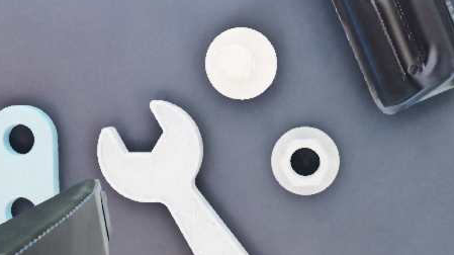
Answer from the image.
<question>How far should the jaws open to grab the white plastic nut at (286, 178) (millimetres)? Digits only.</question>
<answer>33</answer>
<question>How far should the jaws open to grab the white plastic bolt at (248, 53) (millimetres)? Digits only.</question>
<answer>33</answer>
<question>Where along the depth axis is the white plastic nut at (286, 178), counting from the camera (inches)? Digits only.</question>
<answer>12.3</answer>
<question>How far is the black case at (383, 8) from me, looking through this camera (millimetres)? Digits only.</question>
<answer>308</answer>
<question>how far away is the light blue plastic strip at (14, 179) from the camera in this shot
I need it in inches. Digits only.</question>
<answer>12.1</answer>
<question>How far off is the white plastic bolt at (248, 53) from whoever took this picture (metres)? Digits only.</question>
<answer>0.277</answer>
